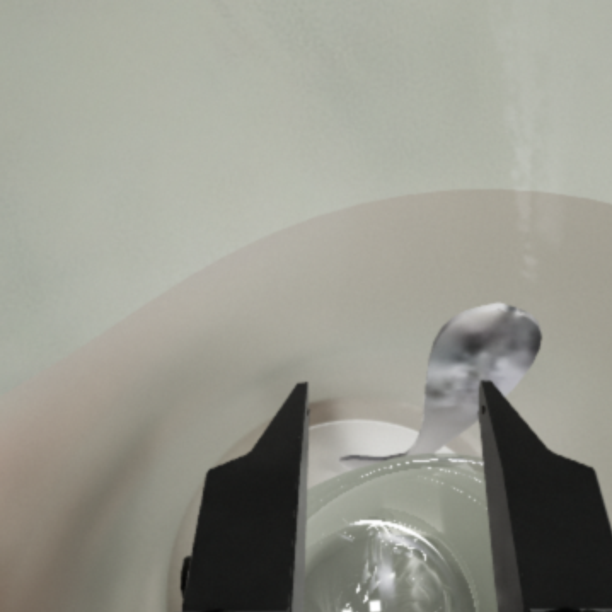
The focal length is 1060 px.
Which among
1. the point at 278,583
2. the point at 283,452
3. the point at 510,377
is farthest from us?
the point at 510,377

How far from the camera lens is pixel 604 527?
131mm

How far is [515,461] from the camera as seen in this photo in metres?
0.144

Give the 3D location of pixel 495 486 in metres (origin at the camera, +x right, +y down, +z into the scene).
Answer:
(0.027, 0.026, 0.151)

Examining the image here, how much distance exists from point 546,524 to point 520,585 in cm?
1.2

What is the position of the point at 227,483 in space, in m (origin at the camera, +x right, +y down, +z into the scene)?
(-0.010, 0.023, 0.142)

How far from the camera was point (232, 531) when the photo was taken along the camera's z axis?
0.134m

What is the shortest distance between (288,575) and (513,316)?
0.249 feet

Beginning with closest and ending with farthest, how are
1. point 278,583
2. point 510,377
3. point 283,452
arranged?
point 278,583 < point 283,452 < point 510,377

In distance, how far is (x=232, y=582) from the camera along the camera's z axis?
0.413 feet

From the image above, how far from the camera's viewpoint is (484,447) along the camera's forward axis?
16.7 cm

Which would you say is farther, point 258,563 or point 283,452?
point 283,452

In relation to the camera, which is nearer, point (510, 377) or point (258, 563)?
point (258, 563)

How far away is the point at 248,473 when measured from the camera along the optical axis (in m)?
0.144

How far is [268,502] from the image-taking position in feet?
0.453

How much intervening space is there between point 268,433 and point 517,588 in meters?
0.045

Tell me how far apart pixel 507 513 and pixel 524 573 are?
0.041 feet

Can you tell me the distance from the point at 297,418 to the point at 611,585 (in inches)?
2.17

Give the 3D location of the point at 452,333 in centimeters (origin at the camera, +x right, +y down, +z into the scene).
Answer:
(2.6, 0.5, 19.0)

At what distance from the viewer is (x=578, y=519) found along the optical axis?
0.436ft

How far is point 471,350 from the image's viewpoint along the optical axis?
19.6 centimetres
